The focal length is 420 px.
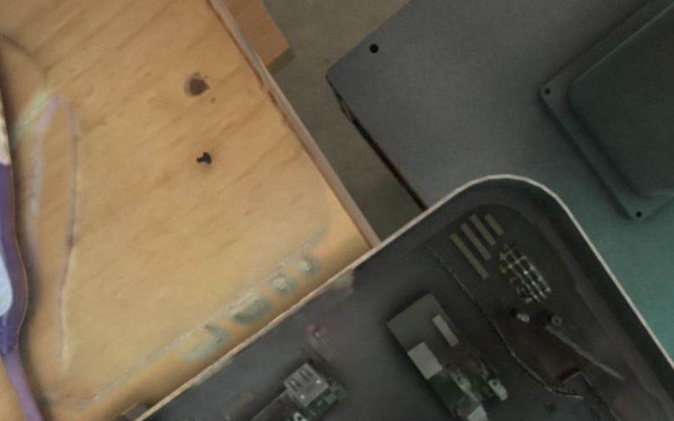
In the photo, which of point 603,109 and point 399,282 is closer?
point 399,282

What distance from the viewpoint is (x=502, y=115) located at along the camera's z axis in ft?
1.534

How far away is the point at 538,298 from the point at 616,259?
0.374m

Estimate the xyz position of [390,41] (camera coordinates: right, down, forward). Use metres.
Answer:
(0.063, -0.184, 0.487)

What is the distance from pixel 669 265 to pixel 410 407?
445 mm

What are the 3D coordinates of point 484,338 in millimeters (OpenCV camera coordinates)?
(60, 53, 162)

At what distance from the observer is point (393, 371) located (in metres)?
0.167

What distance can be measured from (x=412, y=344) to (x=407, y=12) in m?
0.424

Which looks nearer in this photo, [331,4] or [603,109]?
[603,109]

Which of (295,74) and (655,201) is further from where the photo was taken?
(295,74)

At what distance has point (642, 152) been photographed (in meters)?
0.378

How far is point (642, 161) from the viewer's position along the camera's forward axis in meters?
0.386

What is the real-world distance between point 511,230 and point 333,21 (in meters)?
0.866

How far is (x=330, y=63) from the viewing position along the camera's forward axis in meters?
0.929

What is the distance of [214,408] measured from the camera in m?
0.176

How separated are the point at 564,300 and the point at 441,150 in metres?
0.335

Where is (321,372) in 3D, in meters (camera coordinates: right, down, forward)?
(-0.005, 0.066, 0.169)

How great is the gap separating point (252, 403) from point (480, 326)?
99mm

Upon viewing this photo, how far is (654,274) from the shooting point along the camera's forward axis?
1.440 feet

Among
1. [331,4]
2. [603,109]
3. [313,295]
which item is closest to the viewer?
[313,295]

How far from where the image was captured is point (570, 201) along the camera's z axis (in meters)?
0.455

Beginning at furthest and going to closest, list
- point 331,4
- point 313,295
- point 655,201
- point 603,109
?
point 331,4 > point 655,201 > point 603,109 > point 313,295

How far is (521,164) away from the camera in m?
0.463
